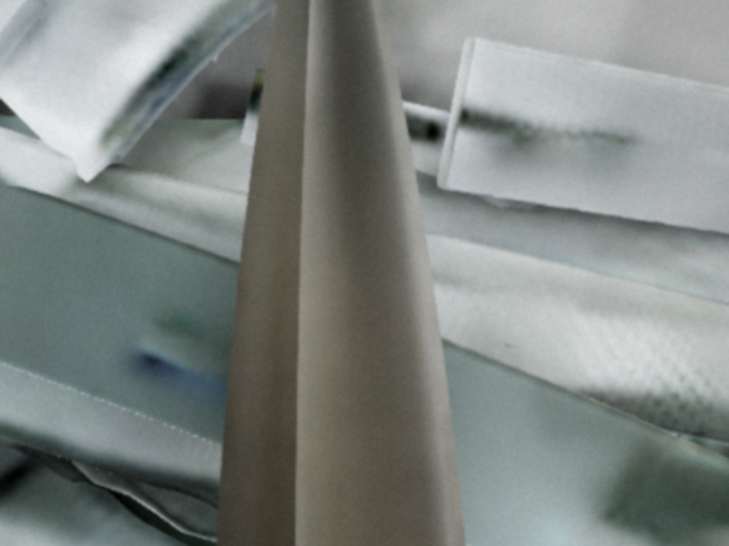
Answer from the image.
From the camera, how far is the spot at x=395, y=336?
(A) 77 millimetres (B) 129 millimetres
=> A
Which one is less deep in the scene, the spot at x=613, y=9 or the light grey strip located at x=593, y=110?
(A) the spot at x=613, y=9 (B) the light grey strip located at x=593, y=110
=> B
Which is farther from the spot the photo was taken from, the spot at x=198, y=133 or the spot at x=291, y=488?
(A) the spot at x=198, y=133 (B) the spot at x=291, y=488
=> A
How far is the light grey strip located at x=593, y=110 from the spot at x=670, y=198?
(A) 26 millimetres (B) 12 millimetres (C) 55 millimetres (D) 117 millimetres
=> A
